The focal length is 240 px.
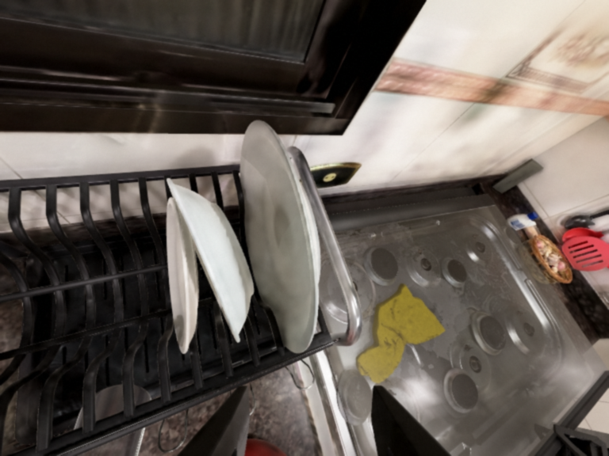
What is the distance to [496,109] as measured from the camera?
0.484 meters

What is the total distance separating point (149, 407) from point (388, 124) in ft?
1.573

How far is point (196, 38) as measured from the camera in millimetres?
247

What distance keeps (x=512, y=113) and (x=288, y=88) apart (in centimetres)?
50.9

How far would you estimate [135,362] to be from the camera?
0.371 metres

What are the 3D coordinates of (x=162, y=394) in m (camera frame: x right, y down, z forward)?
(-0.129, 0.152, 0.221)

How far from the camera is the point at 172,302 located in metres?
0.315

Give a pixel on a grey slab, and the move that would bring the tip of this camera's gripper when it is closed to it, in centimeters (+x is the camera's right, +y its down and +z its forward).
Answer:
(531,169), offset (79.3, -26.4, 77.1)

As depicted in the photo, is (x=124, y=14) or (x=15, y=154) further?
(x=15, y=154)

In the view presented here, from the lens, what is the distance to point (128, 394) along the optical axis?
214 mm

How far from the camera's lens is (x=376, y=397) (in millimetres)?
75

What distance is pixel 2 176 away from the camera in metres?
0.269

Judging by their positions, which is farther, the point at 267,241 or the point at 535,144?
the point at 535,144

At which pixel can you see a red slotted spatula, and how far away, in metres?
(594, 241), 0.750 metres

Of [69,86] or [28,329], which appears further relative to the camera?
[28,329]

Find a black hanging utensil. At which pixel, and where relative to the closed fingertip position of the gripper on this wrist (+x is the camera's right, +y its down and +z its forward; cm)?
(574, 222), offset (88.6, -7.7, 71.9)

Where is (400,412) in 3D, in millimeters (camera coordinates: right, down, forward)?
(25, 48, 63)

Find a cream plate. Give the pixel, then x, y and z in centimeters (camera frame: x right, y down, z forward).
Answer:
(186,318), at (-9.7, 7.5, 20.1)

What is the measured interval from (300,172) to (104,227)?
0.356 m

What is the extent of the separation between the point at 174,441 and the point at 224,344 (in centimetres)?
25.7

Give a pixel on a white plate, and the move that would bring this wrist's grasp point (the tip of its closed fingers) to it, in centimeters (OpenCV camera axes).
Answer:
(276, 239), offset (-3.8, -4.3, 22.6)

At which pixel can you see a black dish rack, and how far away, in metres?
(259,360), 0.254 metres

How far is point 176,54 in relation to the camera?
0.249 m
